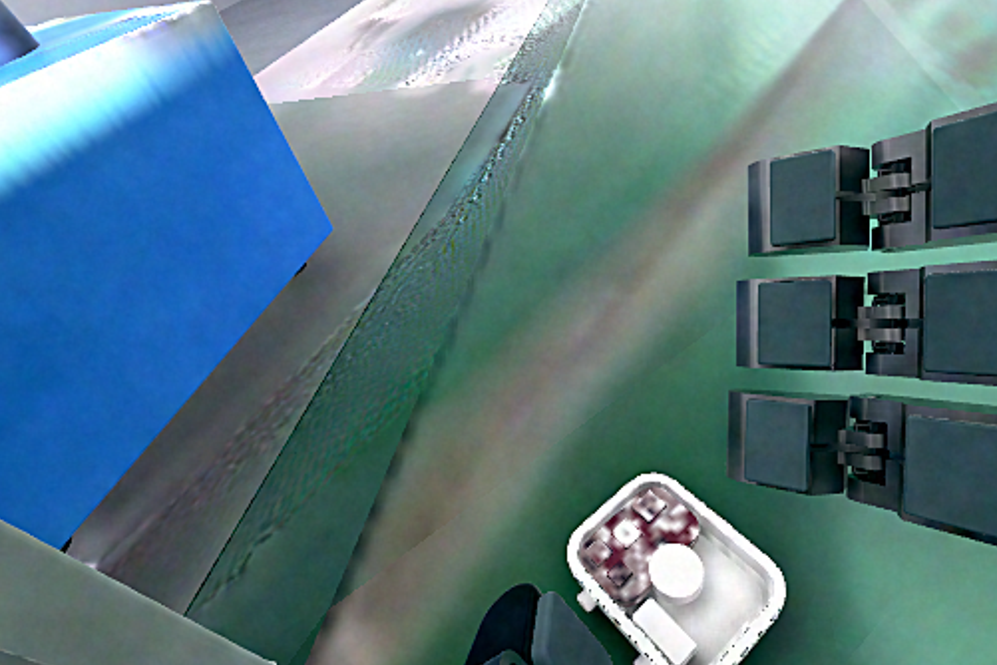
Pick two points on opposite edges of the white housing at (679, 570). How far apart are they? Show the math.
Real size ≈ 4.1 cm
Opposite edges: (625, 635), (722, 519)
Size in the image = √((722 − 625)² + (635 − 519)²) = 151 px
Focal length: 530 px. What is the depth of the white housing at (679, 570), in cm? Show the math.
Distance = focal length × real size ÷ size in the image = 530 × 4.1 ÷ 151 = 14.4 cm
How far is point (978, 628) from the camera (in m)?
0.135
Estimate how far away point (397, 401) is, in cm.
21.6
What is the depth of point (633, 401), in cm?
20.3
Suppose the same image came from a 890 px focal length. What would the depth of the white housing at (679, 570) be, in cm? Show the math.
Distance = focal length × real size ÷ size in the image = 890 × 4.1 ÷ 151 = 24.2 cm
